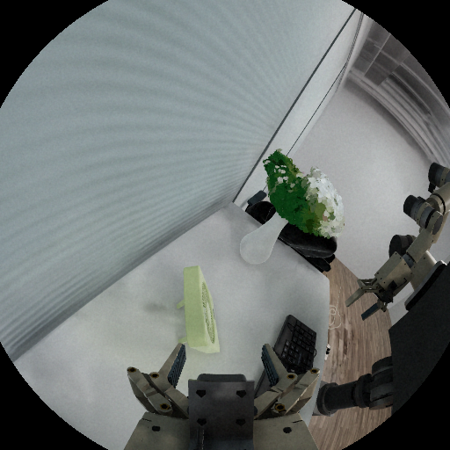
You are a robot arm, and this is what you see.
1. Sideways adjustment for the light green desk fan at pixel (195, 283) in centimeters? Count right as positive.
-4.3
2. is the white flower bouquet at pixel (306, 195) left of the jaws
nope
3. how far is the black keyboard at pixel (301, 347) in front of gripper along the direction its pointing
Report lengths in centimeters.
23.1
4. left or right of the gripper, the spot at pixel (371, 284)?
right
